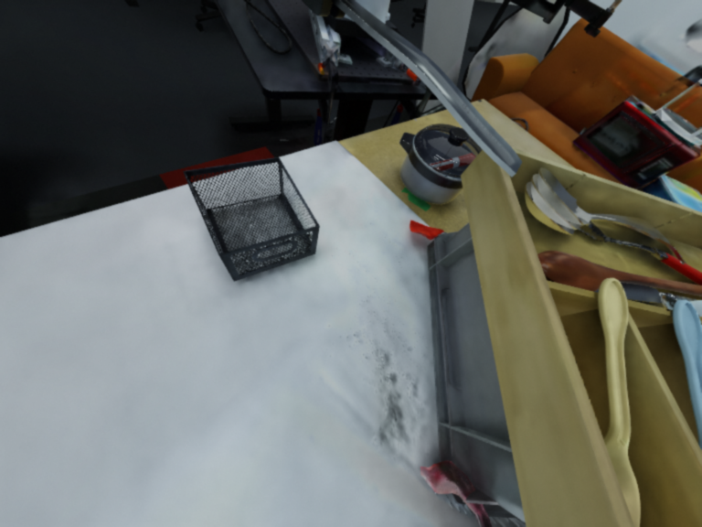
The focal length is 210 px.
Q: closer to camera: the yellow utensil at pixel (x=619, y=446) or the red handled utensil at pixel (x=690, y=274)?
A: yellow utensil
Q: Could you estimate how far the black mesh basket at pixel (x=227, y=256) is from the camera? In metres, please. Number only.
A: 0.193
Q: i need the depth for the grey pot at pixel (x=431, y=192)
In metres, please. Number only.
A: 0.354
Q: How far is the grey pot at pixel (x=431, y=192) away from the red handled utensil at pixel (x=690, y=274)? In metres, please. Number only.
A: 0.292
